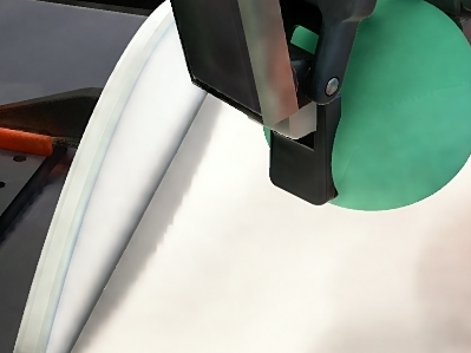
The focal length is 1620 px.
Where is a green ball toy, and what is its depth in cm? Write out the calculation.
Position in the image: (390, 133)
Endpoints: (397, 208), (424, 1)
Apparent size = sqrt((424 - 397)^2 + (208 - 1)^2) = 209 px
Actual size ≈ 6.0 cm
Distance = focal length * actual size / apparent size = 1620 * 6.0 / 209 = 46.5 cm
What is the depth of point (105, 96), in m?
0.52
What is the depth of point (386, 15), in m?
0.46
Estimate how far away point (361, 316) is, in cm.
51.1
